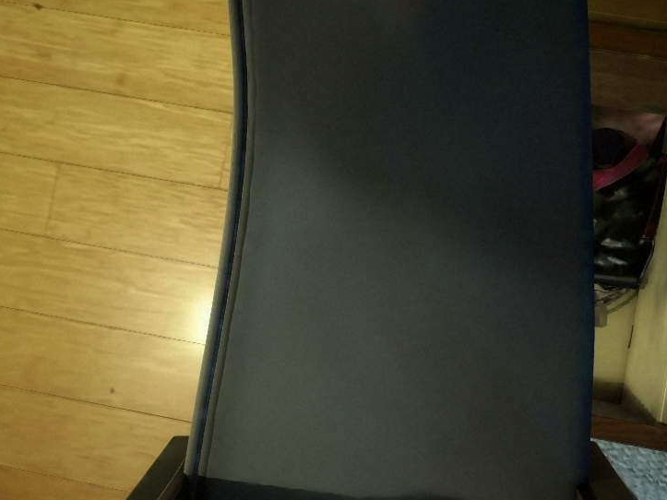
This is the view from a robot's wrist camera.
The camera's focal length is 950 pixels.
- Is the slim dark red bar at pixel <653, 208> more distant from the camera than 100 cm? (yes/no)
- no
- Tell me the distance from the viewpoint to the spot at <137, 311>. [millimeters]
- Roughly 1689 mm.
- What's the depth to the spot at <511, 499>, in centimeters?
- Its depth is about 13.1 cm.
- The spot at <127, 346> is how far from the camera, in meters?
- About 1.687 m from the camera.
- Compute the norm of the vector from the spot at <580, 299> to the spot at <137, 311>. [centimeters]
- That's roughly 160.5 cm.
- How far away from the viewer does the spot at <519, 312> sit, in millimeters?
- Somewhere near 132 mm.
